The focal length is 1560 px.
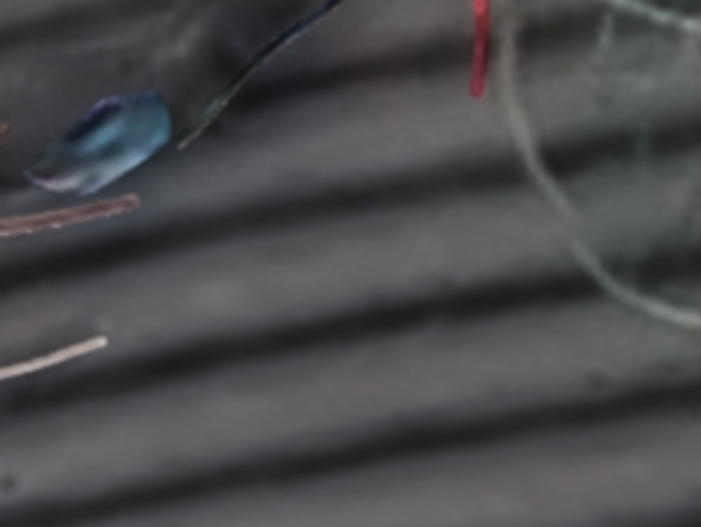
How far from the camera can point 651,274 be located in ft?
0.744

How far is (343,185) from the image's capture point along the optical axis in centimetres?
24.4

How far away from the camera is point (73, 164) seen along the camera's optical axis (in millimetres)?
239

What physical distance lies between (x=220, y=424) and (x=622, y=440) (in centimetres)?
6.2

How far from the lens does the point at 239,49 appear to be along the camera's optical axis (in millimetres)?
252

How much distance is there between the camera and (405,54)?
0.243 meters

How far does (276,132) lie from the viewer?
248 mm

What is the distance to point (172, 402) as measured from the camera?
248 mm

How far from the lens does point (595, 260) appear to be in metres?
0.229

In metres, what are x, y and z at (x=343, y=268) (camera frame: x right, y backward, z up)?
(-0.001, -0.242, -0.001)

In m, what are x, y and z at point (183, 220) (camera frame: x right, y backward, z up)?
(-0.026, -0.253, 0.007)

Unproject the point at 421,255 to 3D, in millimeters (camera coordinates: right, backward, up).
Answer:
(11, -238, 1)

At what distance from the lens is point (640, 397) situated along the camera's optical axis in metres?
0.225
